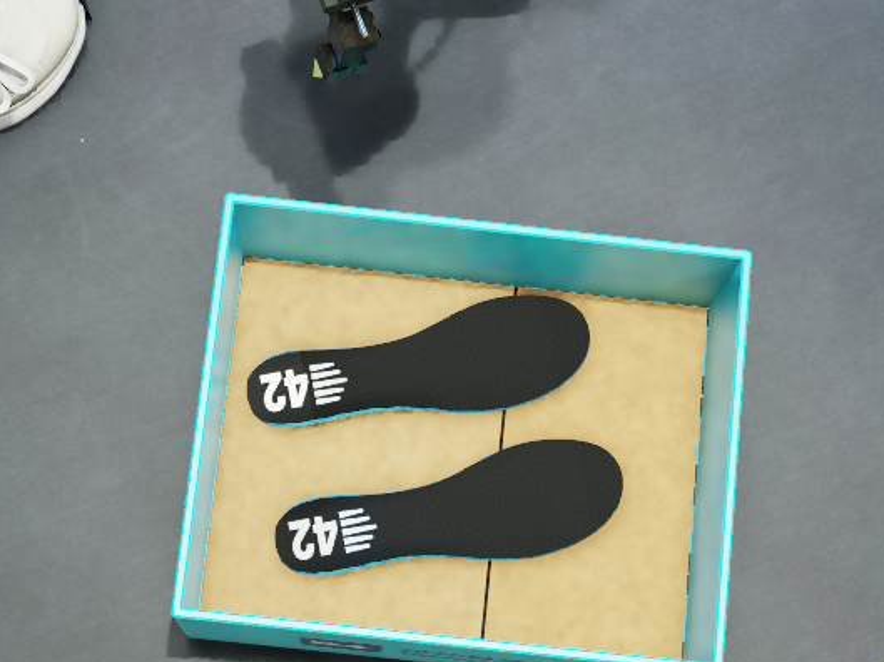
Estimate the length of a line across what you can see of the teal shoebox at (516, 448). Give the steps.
True size ~ 38.1 cm
Edges: (197, 413), (736, 473)
Size in pixels = sqrt((736 - 197)**2 + (473 - 413)**2) = 542 px
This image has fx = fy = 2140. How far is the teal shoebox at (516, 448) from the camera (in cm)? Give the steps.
Depth = focal length * true size / size in pixels = 2140 * 38.1 / 542 = 150.4 cm
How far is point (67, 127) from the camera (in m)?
1.639
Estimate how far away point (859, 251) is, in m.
1.654
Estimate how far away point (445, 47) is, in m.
1.671
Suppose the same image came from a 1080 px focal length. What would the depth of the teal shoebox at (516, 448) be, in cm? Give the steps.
Depth = focal length * true size / size in pixels = 1080 * 38.1 / 542 = 75.9 cm
